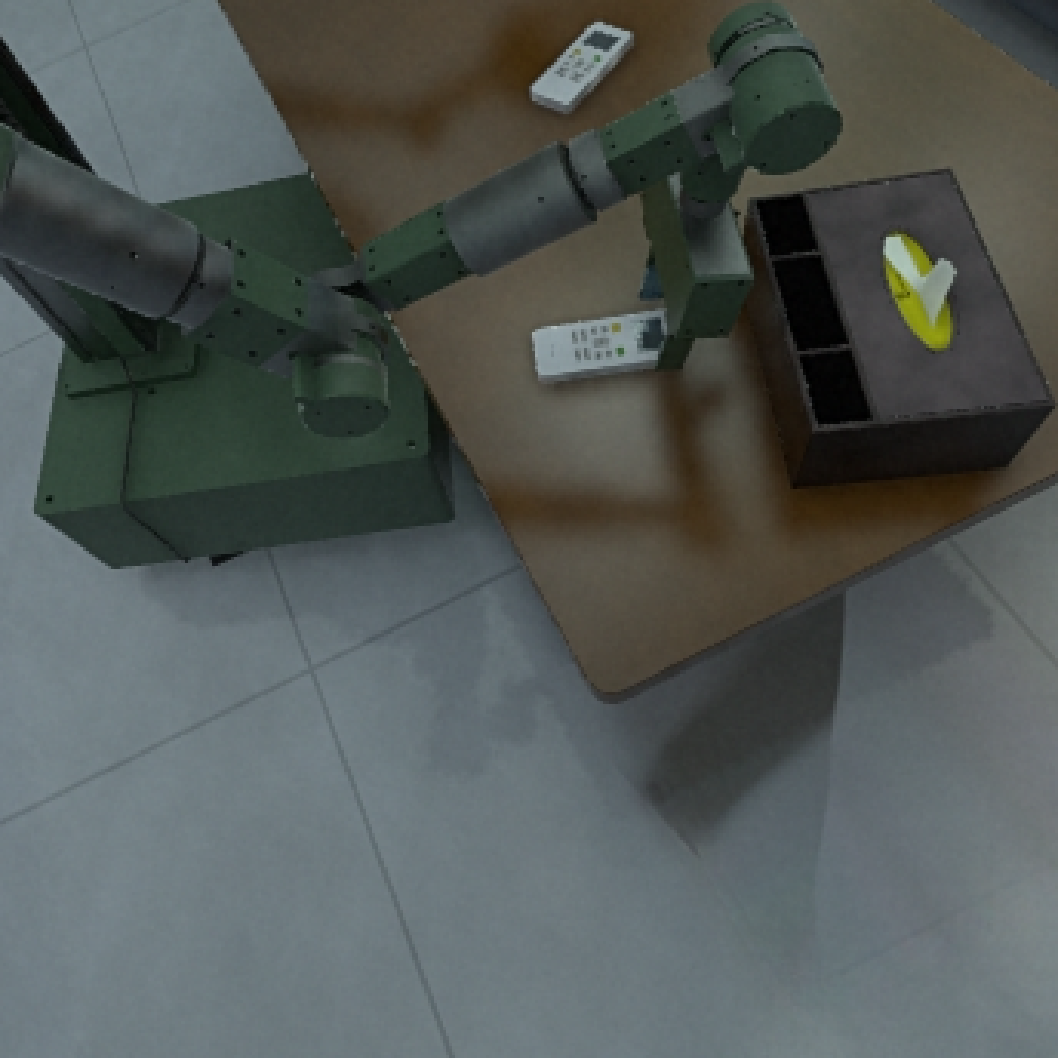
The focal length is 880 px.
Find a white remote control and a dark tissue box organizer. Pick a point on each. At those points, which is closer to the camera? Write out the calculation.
White remote control: pixel (552, 349), depth ≈ 82.3 cm
Dark tissue box organizer: pixel (816, 244), depth ≈ 72.6 cm
Compare the depths: 72.6 < 82.3
Answer: dark tissue box organizer
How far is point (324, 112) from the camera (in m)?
1.081
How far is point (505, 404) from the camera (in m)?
0.822
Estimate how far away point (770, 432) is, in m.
0.754
